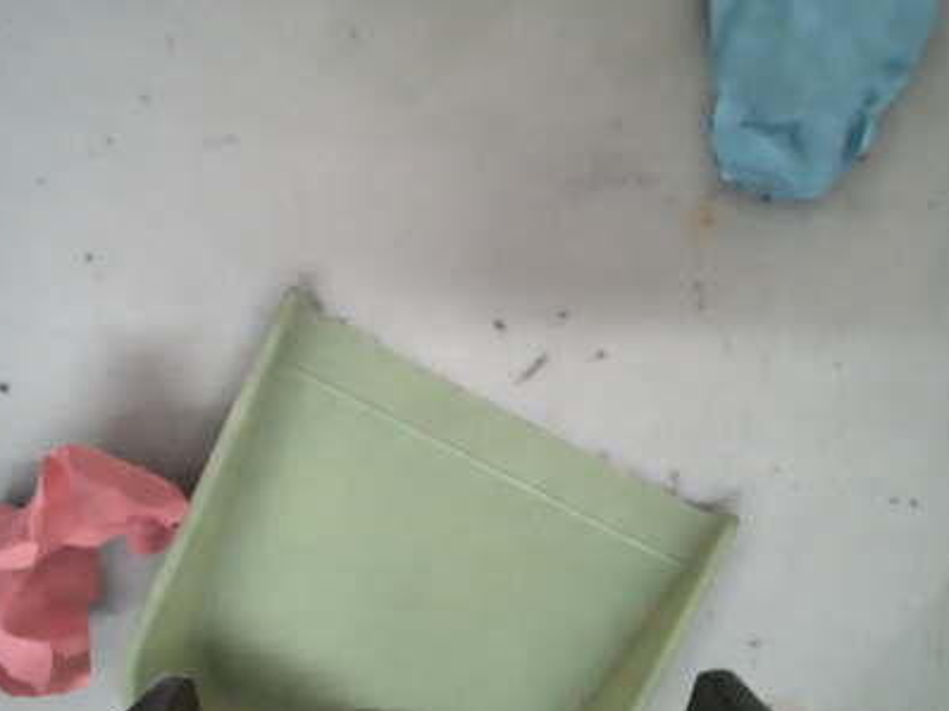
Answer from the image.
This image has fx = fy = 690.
closest to end effector among the point at column 623, row 254 and the light green dustpan near column 492, row 602: The light green dustpan near column 492, row 602
TCP advance needed to reach the point at column 401, row 48: 13 cm
sideways move to the point at column 401, row 48: Left 1 cm
